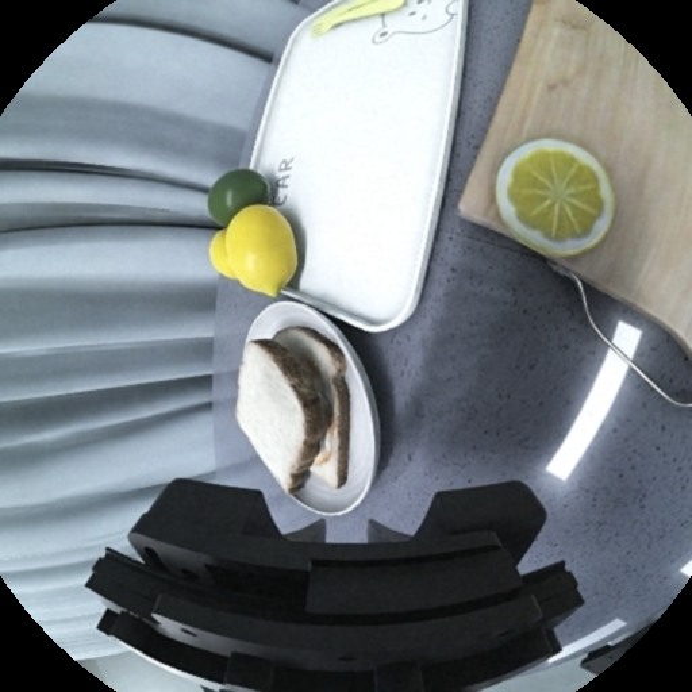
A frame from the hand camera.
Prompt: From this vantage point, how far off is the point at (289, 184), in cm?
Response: around 25.2 centimeters

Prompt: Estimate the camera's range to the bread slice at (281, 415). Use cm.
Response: around 21.2 centimeters

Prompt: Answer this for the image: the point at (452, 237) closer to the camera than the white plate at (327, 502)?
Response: yep

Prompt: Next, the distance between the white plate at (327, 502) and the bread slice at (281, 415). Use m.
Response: around 0.099 meters

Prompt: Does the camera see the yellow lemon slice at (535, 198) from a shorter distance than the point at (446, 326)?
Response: yep

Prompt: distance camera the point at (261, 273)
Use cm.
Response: around 21.7 centimeters

